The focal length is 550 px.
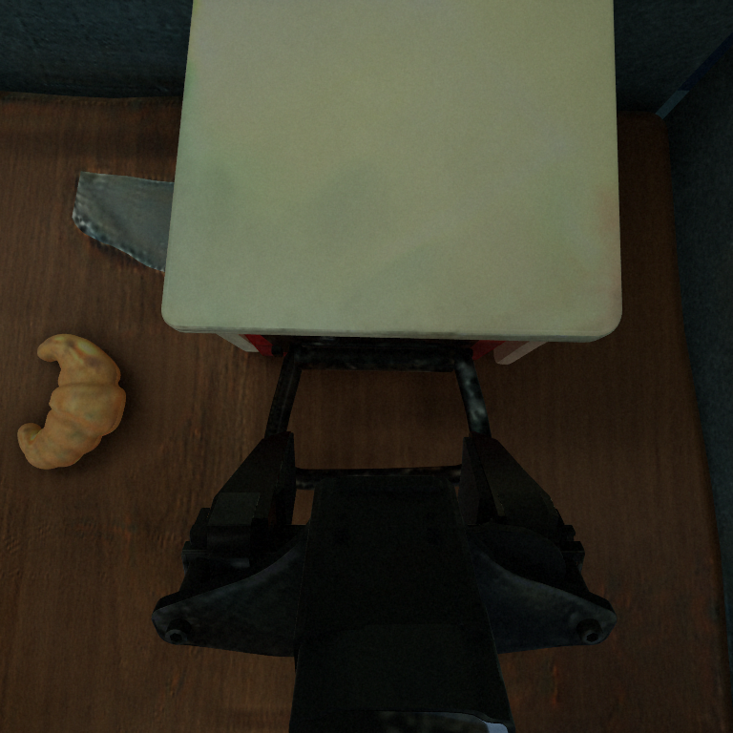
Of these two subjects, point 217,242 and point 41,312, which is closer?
point 217,242

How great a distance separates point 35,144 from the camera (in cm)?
30.1

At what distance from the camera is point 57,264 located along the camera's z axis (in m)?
0.292

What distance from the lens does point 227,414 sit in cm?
28.2

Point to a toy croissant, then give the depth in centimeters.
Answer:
(86,376), 26.3 centimeters

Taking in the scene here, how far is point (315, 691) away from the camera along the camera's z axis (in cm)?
7.3

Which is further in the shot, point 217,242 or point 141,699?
point 141,699

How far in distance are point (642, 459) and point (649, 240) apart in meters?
0.118

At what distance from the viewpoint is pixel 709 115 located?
0.296 meters

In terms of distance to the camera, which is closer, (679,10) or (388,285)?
(388,285)

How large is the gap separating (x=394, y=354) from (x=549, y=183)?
0.091m

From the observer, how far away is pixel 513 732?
70mm

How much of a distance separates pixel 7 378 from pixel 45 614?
0.118m

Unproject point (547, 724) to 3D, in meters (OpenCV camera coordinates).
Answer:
(0.086, 0.171, 0.264)

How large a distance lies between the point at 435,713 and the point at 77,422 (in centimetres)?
23.7

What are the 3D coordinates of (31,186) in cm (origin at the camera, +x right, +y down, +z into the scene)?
(-18.0, -9.7, 29.8)

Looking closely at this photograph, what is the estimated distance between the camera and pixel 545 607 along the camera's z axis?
121 mm

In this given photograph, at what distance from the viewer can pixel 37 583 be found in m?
0.268
